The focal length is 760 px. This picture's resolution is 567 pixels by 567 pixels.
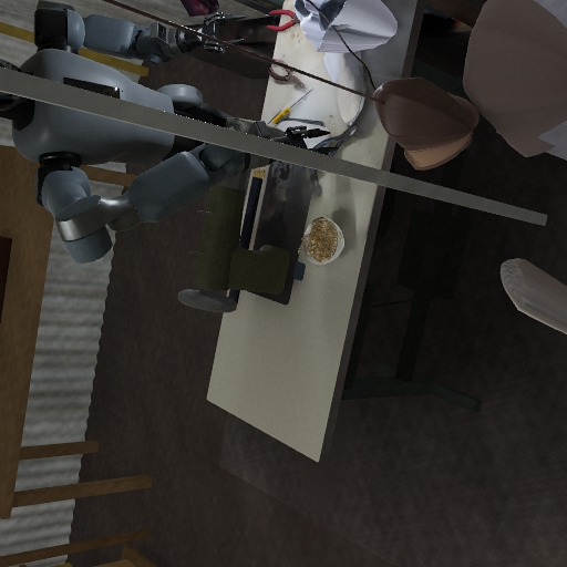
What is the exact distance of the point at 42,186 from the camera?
179.1 centimetres

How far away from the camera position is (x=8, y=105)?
5.723 ft

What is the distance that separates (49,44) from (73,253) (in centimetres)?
63.7

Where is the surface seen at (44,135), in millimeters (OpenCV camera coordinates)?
(-565, -350, 1791)

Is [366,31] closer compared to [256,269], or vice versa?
[366,31]

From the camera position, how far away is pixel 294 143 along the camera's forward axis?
1.783 metres

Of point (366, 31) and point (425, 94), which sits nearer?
point (425, 94)

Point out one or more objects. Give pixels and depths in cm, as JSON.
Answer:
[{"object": "sewing machine", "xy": [288, 183], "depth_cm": 198.8}, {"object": "white container", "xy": [340, 248], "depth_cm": 178.9}, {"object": "brown bag", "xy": [415, 101], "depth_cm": 150.2}]

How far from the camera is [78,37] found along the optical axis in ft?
6.276

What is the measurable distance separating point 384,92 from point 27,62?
0.914 meters

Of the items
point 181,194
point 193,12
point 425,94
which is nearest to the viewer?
point 425,94

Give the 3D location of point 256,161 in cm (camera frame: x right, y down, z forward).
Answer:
(-6.2, -27.7, 171.4)

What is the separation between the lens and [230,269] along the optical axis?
186.3 cm

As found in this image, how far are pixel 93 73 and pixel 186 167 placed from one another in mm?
435

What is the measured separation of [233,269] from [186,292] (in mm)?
128

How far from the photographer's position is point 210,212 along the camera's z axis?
1842mm

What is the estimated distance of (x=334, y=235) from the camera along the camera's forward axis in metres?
1.786

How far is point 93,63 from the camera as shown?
1883mm
